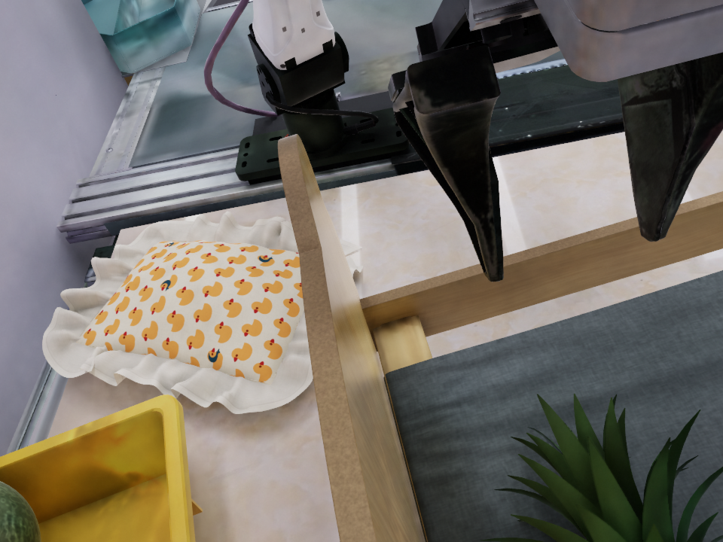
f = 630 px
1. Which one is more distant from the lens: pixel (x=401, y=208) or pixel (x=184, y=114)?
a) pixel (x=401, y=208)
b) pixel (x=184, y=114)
b) pixel (x=184, y=114)
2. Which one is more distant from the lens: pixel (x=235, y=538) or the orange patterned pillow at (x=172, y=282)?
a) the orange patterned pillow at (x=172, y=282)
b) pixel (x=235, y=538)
a) the orange patterned pillow at (x=172, y=282)
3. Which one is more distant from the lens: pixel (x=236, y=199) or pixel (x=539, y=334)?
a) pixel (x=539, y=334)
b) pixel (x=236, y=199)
b) pixel (x=236, y=199)
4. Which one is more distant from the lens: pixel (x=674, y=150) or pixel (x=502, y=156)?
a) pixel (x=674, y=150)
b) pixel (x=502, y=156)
b) pixel (x=502, y=156)
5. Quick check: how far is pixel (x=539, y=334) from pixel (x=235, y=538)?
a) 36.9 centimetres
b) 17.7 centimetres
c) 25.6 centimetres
c) 25.6 centimetres
